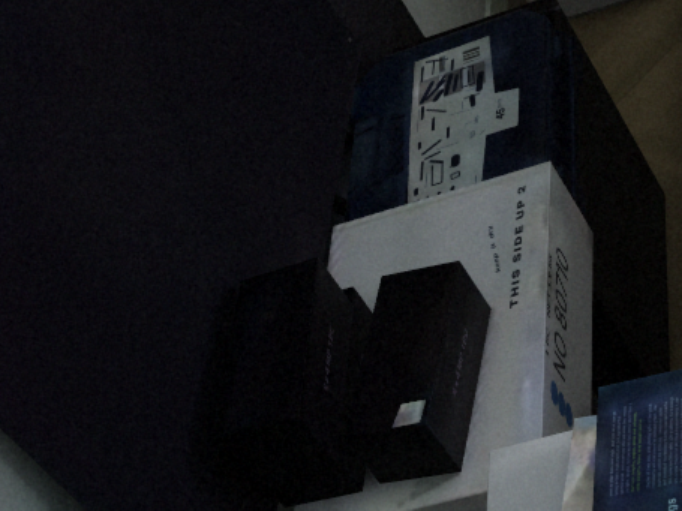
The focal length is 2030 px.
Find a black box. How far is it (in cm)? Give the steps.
Position in the image: (444, 355)
Edges: (397, 480), (437, 265)
Span in pixels = sqrt((437 - 397)**2 + (480 - 265)**2) = 219 px
Real span ~ 21.9 cm
Depth = focal length * real span / span in pixels = 2030 * 21.9 / 219 = 203.0 cm
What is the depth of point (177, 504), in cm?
184.4
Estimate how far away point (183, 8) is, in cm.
213.7
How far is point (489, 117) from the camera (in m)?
2.38
